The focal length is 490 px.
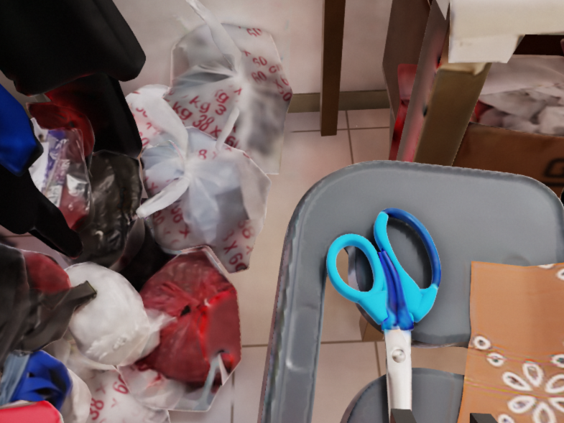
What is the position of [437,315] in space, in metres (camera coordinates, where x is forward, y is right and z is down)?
(0.301, 0.096, 0.065)

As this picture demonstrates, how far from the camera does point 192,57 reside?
129.5 centimetres

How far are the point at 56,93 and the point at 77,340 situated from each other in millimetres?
506

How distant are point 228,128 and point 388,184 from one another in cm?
78.6

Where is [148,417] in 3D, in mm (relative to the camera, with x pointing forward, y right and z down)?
(1029, -281, 434)

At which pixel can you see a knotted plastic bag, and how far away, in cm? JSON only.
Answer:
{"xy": [177, 182], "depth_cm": 107.1}

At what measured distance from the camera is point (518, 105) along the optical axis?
58.1 cm

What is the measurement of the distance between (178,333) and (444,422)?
85.9 cm

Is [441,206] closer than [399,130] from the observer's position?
Yes

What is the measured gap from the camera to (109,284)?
3.245ft

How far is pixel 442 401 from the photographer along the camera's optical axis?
0.27 metres

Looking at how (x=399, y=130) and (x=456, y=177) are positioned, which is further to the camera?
(x=399, y=130)

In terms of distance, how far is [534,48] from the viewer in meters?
1.01

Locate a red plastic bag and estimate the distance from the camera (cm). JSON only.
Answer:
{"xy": [204, 343], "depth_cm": 105.9}

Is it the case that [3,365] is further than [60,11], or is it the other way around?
[3,365]

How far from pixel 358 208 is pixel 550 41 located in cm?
89.2

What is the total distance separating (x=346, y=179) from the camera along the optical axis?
1.184 feet

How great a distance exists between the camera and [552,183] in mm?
628

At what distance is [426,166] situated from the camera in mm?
361
